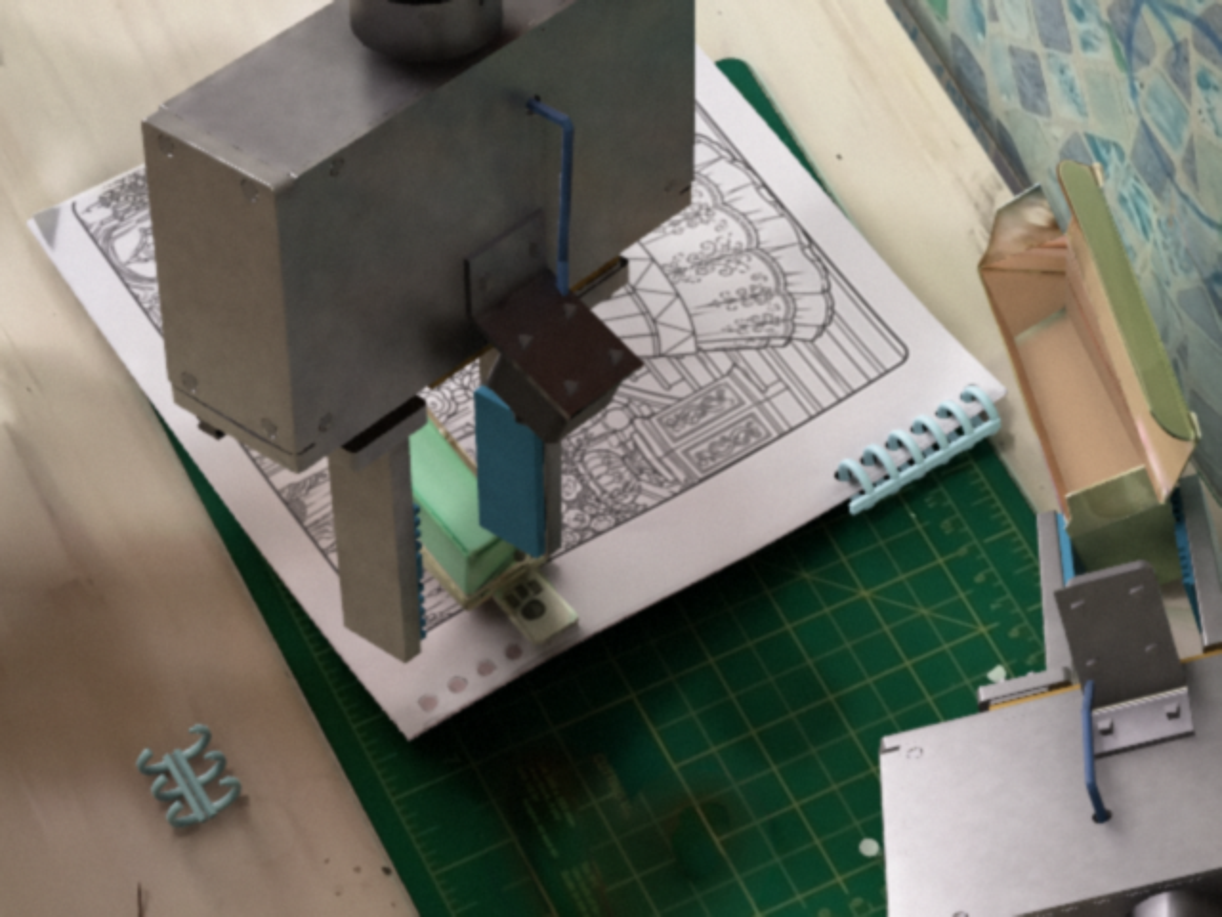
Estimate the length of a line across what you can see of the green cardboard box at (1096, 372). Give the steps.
Real size ≈ 12.2 cm
Endpoints: (1033, 185), (1167, 582)
Apparent size = √((1167 - 1033)² + (582 - 185)²) = 419 px
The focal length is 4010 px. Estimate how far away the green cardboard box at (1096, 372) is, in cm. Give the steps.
Depth = focal length × real size / apparent size = 4010 × 12.2 / 419 = 116.8 cm
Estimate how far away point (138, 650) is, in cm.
115.0
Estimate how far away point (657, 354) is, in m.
1.204
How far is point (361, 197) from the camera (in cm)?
91.2
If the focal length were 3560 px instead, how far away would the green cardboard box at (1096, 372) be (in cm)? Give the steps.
Depth = focal length × real size / apparent size = 3560 × 12.2 / 419 = 103.7 cm
